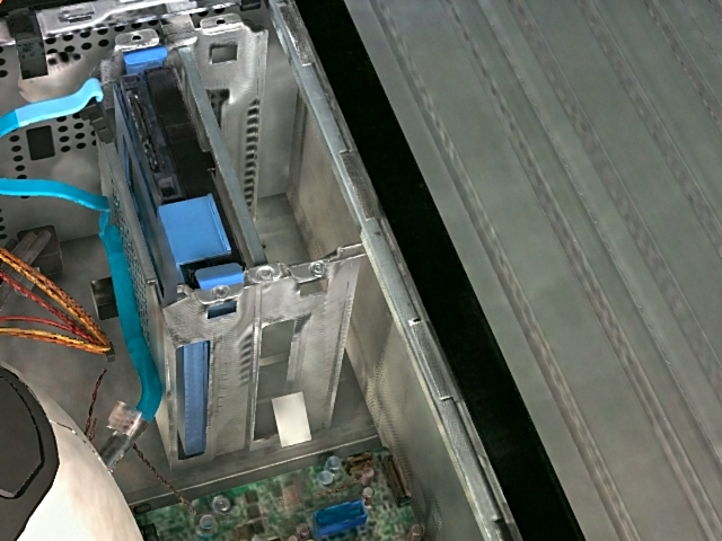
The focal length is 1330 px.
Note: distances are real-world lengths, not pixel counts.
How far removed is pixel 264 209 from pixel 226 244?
190 millimetres

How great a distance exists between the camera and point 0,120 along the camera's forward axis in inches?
18.88

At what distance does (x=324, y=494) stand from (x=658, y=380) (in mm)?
185

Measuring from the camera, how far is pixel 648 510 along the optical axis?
2.023 feet

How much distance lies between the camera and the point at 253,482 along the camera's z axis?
0.58 meters

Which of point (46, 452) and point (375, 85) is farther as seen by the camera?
point (375, 85)

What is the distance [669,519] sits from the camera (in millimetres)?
615

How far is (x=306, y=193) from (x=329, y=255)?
0.16 metres

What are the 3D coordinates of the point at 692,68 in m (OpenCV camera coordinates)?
(0.194, -0.119, 0.782)

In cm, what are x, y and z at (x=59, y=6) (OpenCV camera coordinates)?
(-11.8, -10.4, 52.3)

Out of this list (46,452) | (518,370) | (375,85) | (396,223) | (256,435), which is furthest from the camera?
(518,370)

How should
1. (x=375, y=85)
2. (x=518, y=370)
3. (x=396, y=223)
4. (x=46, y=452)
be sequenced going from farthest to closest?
(x=518, y=370)
(x=375, y=85)
(x=396, y=223)
(x=46, y=452)

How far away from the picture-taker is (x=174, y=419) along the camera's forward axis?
553mm

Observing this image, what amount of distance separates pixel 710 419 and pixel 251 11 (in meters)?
0.29

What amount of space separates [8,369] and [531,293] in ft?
1.39

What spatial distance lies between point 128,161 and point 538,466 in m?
0.23

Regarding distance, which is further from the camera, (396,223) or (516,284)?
(516,284)

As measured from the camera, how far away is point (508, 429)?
0.44 metres

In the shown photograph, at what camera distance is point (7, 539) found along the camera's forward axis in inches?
10.00

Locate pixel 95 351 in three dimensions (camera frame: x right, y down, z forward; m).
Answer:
(-0.113, 0.034, 0.566)

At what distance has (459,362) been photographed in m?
0.45

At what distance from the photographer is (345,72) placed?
51.3cm

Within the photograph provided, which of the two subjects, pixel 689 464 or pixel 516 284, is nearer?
pixel 689 464
